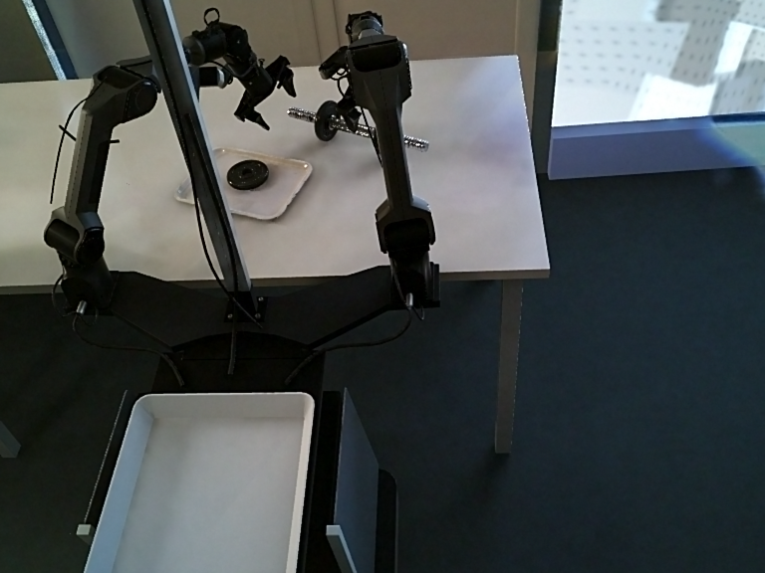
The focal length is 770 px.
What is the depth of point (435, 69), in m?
1.94
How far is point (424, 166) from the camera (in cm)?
167.8
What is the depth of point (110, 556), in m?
1.12
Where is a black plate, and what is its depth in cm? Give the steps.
Pixel: (256, 181)
Edges: (227, 174), (268, 174)
Size in pixels = 268 - 227 = 41 px
Real size: about 9.3 cm
Depth = focal length * real size / size in pixels = 770 * 9.3 / 41 = 174.7 cm
